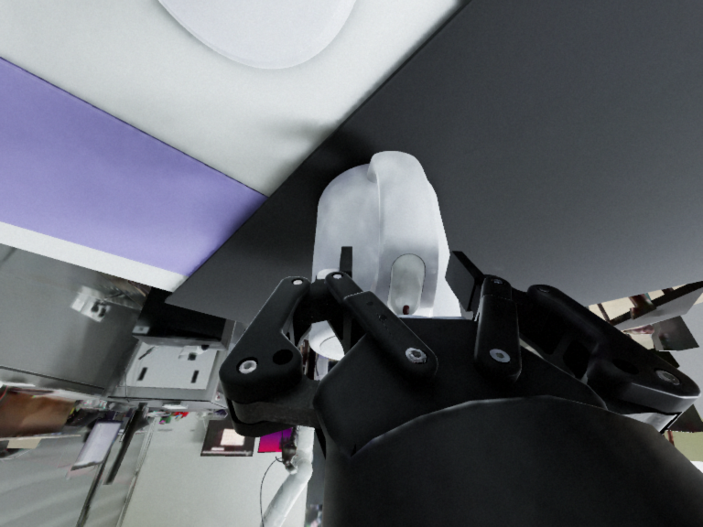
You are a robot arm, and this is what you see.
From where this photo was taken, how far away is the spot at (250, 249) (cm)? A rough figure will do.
~36 centimetres
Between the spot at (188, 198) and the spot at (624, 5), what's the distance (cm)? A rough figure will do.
~39 centimetres
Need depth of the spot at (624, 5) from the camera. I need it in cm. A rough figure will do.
~15 centimetres
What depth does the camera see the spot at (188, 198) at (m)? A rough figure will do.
~0.29 metres
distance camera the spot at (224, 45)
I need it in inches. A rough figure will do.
~6 inches
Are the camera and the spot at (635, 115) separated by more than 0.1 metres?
yep
